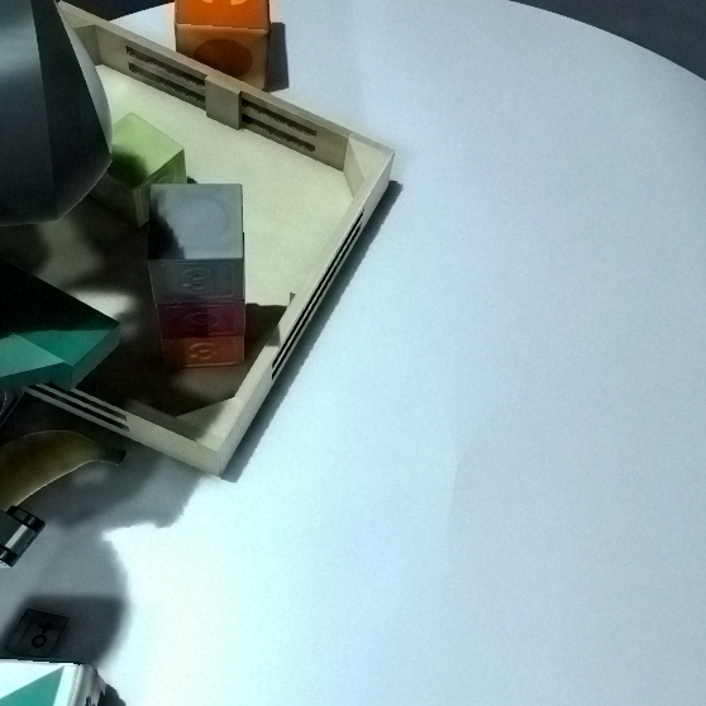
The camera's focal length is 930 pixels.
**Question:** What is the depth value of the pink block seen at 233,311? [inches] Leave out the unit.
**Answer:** 25.1

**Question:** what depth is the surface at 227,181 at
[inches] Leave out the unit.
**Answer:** 30.9

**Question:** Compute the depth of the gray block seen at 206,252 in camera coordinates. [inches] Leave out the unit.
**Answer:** 22.5

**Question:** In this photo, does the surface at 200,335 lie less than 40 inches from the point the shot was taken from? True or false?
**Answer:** true

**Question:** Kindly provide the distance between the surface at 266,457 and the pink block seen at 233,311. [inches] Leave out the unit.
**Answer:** 4.6

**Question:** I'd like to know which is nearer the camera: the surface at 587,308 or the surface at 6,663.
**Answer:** surface at 6,663

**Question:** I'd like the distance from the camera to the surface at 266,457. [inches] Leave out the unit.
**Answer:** 27.4

